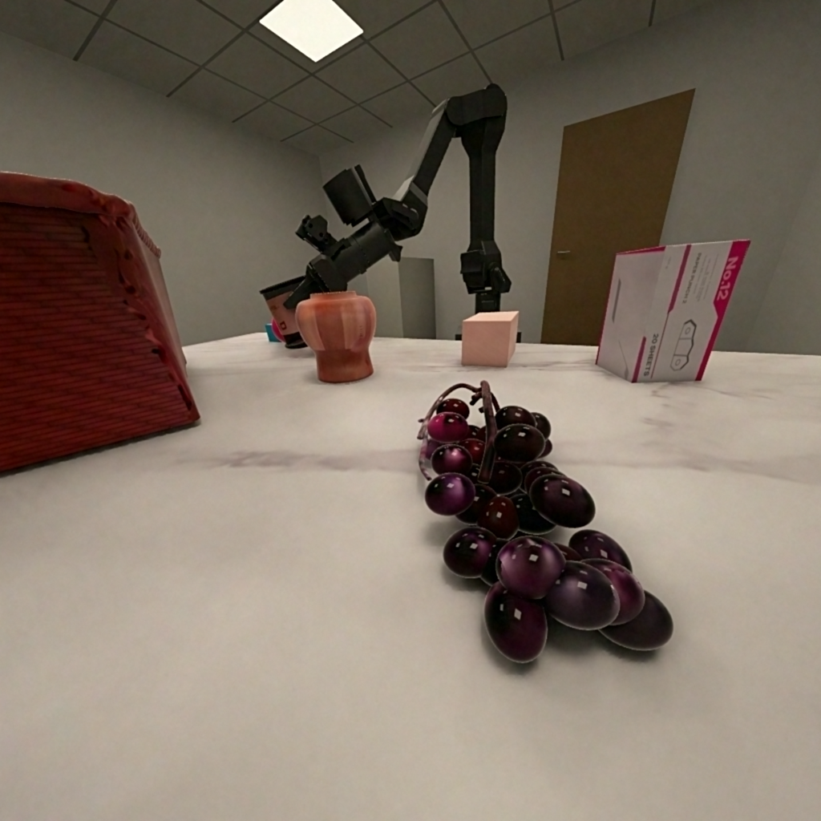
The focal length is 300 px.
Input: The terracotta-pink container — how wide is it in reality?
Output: 0.082 metres
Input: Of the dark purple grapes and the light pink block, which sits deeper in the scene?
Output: the light pink block
